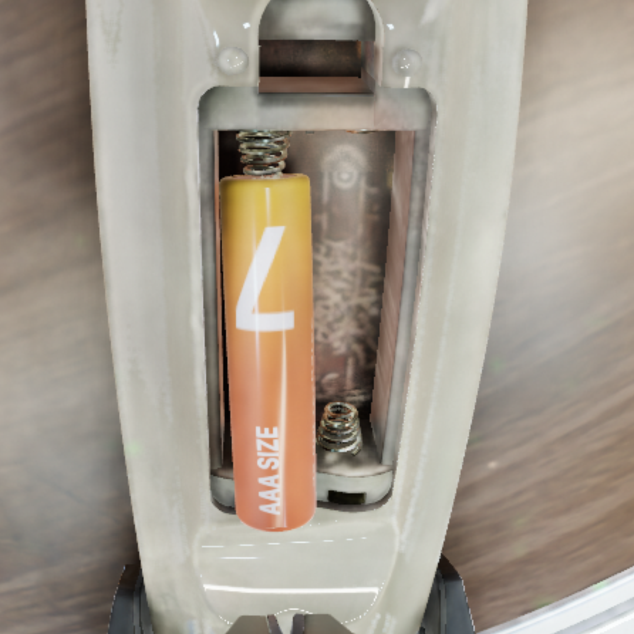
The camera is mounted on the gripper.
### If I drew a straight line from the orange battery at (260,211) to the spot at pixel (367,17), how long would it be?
around 0.023 metres

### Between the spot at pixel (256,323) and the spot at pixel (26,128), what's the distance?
around 0.043 metres

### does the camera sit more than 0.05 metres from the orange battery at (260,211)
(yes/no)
yes

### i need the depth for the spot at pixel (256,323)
around 0.075 metres

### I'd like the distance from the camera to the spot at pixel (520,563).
around 0.138 metres

